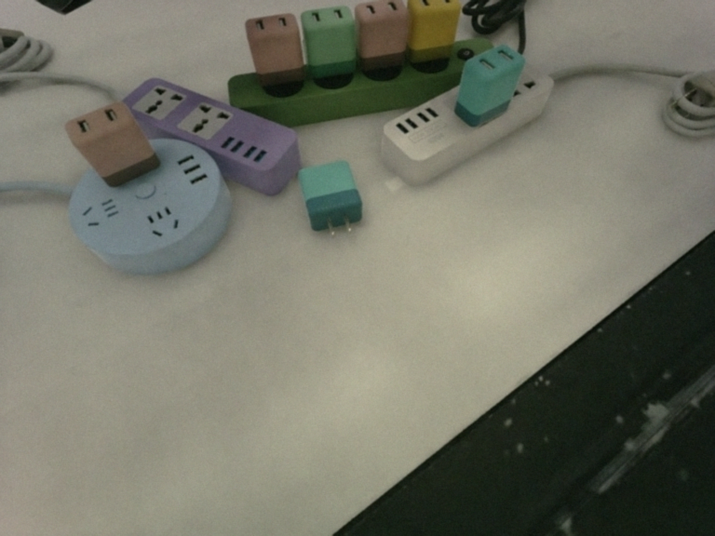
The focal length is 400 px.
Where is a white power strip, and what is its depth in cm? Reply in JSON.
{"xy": [420, 129], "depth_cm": 31.7}
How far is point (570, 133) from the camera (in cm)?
35.7
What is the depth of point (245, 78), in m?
0.354
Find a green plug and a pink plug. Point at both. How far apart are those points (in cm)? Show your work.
Green plug: at (326, 37), depth ≈ 31.7 cm
Pink plug: at (265, 48), depth ≈ 31.4 cm
Difference in the image plane ≈ 4.9 cm
Depth difference = 31.7 − 31.4 = 0.3 cm
Straight-line distance = √(difference in the image plane² + depth difference²) = √(4.9² + 0.3²) = 4.9 cm
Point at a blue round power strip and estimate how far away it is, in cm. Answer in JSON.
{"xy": [127, 221], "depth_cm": 27.9}
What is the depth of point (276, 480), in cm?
22.7
